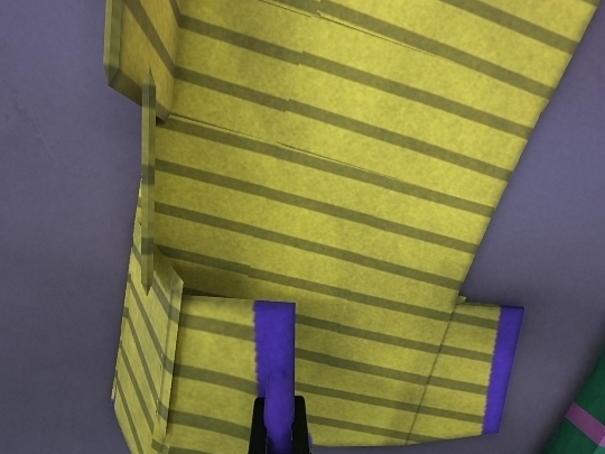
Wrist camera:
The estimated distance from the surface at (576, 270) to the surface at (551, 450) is 0.146 meters.
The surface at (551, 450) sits 0.211 meters from the camera.
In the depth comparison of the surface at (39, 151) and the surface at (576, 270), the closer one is the surface at (39, 151).
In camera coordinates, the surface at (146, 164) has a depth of 0.075 meters.
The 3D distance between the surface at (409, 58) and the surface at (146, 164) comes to 0.151 meters.
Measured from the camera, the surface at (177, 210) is 0.143 meters away.
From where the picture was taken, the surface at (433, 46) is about 0.137 meters away.
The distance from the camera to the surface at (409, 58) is 0.137 meters.
